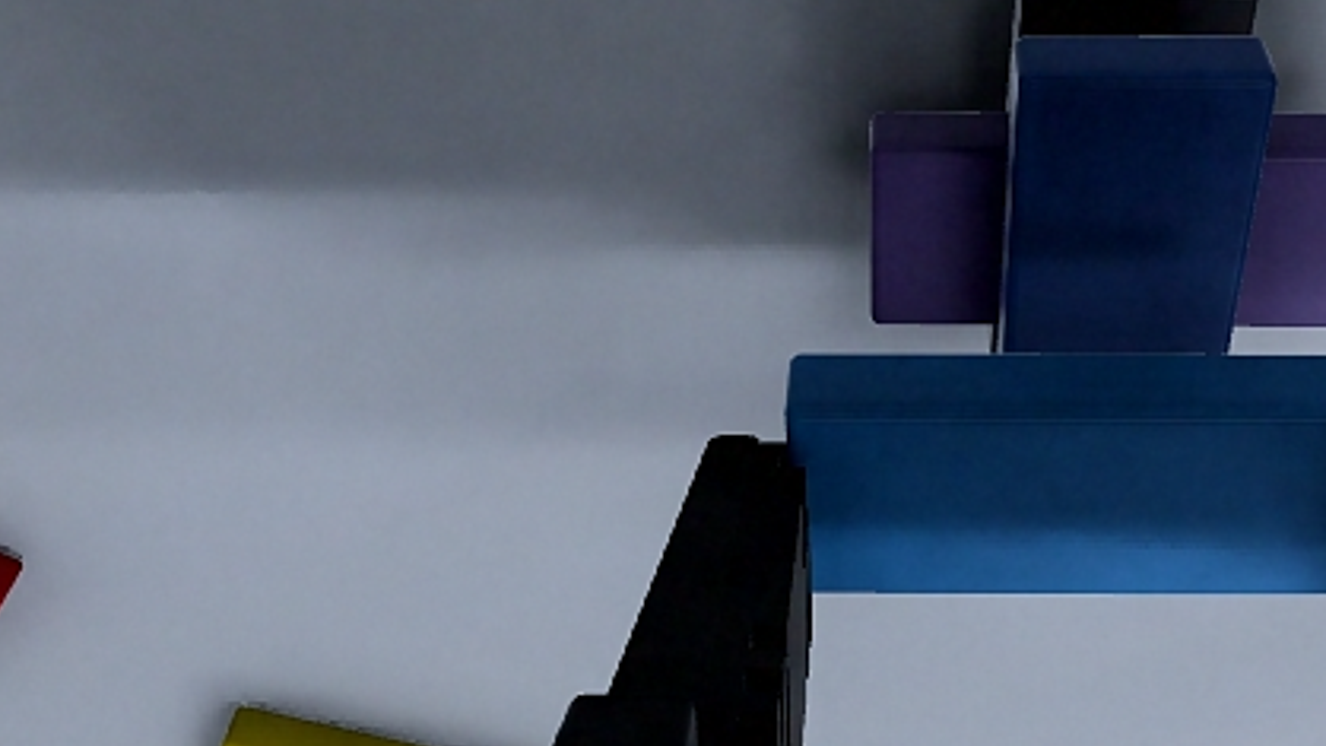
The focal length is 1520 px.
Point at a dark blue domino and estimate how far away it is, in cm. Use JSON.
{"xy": [1130, 131], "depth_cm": 11.6}
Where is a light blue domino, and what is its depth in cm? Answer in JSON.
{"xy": [1146, 506], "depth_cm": 10.9}
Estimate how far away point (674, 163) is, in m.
0.144
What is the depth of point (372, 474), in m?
0.171
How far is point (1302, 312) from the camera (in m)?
0.137
